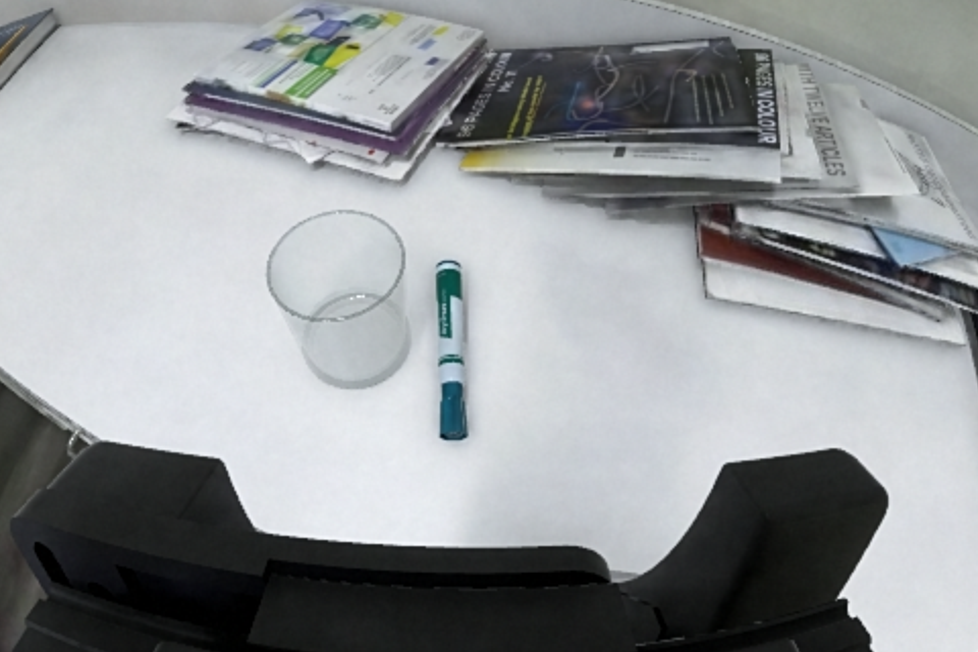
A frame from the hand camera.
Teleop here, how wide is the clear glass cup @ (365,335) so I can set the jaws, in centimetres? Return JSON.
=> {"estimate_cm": 7.4}
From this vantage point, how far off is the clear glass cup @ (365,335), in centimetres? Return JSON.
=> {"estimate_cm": 29.2}
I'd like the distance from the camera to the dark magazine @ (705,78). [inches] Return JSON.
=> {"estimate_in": 17.3}
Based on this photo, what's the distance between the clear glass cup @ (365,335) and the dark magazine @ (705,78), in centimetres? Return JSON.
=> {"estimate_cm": 38.8}
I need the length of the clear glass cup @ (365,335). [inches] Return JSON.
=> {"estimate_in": 4.5}
